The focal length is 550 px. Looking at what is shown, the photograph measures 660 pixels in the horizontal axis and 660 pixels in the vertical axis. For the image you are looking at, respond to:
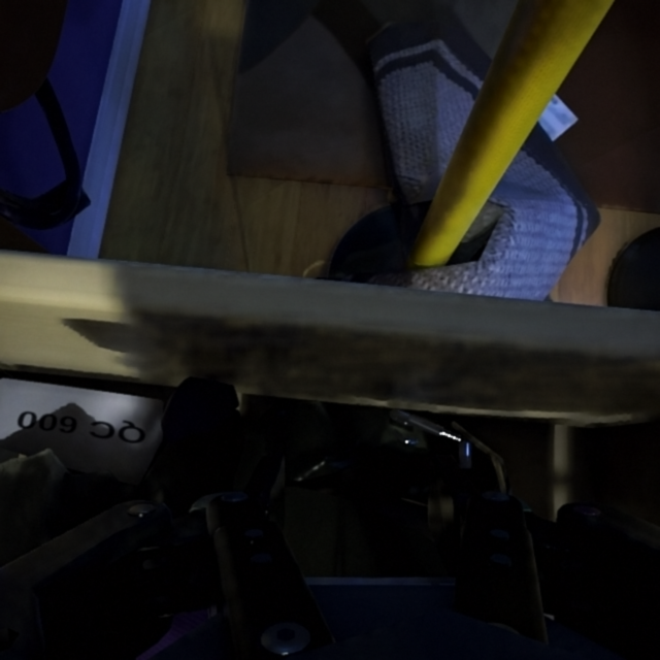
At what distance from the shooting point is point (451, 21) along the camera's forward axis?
125.4 centimetres

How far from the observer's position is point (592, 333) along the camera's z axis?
0.125m

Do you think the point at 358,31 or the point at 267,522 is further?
the point at 358,31

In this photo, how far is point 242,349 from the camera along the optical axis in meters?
0.158

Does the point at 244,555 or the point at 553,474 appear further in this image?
the point at 553,474

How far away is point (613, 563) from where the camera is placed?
11.1 cm

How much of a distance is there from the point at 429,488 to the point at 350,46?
1275mm

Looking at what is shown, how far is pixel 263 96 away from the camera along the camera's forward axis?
47.50 inches

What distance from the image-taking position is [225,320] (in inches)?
5.01

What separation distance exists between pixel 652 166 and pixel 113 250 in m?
1.154

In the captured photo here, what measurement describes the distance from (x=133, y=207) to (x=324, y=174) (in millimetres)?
408

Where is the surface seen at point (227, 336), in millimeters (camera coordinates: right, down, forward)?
(-27, 2, 143)

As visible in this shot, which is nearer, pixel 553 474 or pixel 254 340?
pixel 254 340

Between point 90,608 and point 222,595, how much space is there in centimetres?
3.0

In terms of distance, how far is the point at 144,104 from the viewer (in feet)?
3.964

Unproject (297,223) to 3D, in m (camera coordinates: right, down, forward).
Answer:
(-0.068, -0.223, 1.146)

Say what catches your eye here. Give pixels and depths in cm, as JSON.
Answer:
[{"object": "barrier post", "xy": [538, 48], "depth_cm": 41.7}]

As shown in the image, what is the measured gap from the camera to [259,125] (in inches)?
46.89
